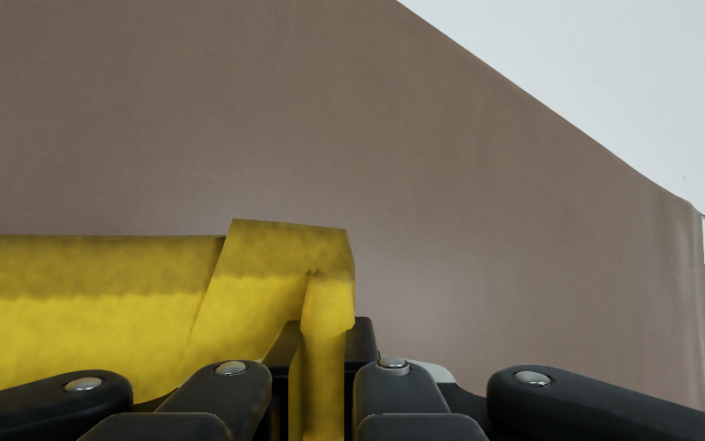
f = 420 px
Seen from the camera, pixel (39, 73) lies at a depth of 209 mm.
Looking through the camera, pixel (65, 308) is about 93 mm away.
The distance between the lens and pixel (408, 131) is 324 mm.
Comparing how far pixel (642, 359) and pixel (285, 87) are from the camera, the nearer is pixel (285, 87).
